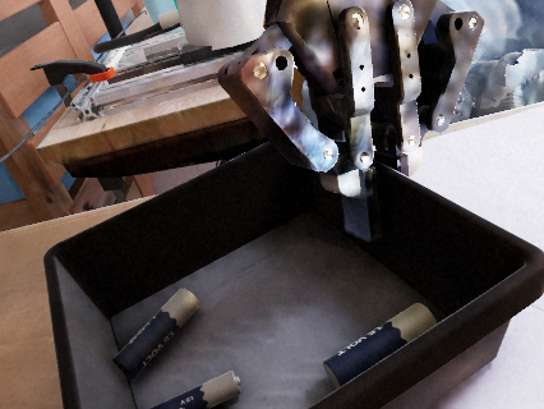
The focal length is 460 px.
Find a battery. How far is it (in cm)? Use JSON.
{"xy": [143, 352], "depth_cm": 22.3}
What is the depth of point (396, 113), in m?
0.21
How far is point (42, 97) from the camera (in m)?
1.51
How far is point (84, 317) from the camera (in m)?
0.23
